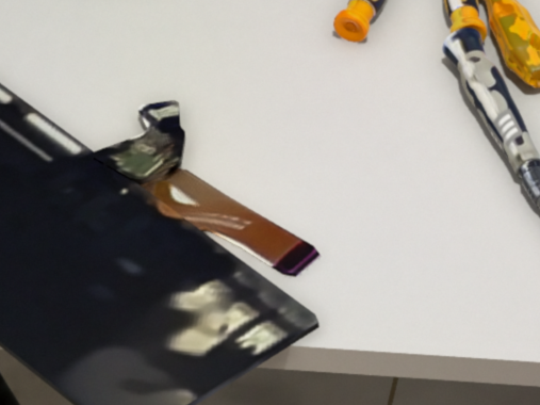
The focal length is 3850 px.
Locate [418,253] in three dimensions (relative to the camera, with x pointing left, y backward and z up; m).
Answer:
(-0.073, -1.906, -0.025)

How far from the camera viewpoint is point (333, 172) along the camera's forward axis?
194.8 centimetres

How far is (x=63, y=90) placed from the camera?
2.00 meters

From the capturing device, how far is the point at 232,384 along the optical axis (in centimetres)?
282.7

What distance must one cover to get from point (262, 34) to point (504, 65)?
129 millimetres

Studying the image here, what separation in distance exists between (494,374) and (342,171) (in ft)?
0.49

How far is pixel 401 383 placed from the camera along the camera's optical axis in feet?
9.24

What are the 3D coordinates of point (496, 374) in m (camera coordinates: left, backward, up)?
(-0.110, -1.863, -0.083)

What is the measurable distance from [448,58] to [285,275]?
6.40 inches

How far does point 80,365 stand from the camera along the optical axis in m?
1.86

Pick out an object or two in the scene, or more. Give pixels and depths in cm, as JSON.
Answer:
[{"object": "yellow screwdriver", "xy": [502, 12], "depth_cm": 199.2}]

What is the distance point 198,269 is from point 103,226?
5.7 centimetres

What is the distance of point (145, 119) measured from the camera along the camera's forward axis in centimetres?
197.2

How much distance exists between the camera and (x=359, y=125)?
196.9 centimetres

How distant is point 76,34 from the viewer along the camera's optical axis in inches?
79.86

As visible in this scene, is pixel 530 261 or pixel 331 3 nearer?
pixel 530 261

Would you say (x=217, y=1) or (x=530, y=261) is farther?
(x=217, y=1)
